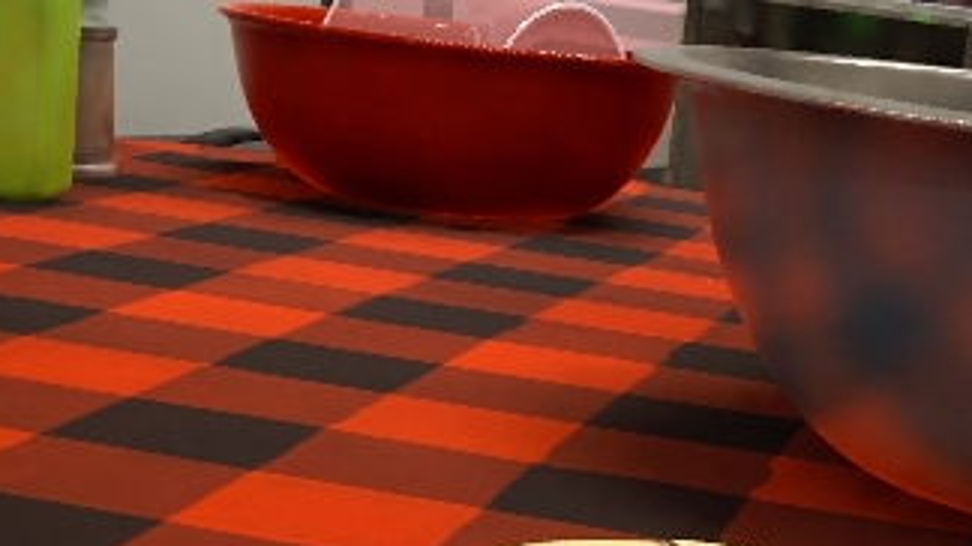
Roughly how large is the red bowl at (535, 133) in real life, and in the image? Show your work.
Actual size ≈ 13.5 cm
Edges: (243, 90), (650, 150)
Apparent size = sqrt((650 - 243)^2 + (150 - 90)^2) = 411 px
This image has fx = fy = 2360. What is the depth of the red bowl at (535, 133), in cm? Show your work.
Distance = focal length * actual size / apparent size = 2360 * 13.5 / 411 = 77.5 cm
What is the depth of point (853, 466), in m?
0.469
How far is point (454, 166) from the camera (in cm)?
75.3
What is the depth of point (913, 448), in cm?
41.9
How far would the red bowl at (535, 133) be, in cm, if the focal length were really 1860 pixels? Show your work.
Distance = focal length * actual size / apparent size = 1860 * 13.5 / 411 = 61.1 cm
